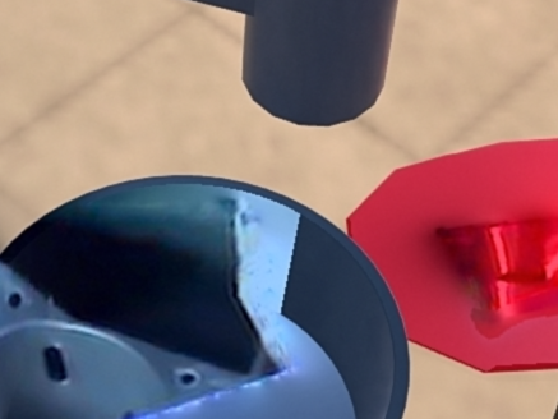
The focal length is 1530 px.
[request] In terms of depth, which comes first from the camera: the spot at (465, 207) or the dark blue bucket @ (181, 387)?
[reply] dark blue bucket @ (181, 387)
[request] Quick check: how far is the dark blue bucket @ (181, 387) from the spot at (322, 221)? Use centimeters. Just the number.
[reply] 16
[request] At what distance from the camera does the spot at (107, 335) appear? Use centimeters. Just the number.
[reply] 115
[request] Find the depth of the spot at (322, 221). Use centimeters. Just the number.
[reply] 109
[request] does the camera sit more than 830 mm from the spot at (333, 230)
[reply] Yes
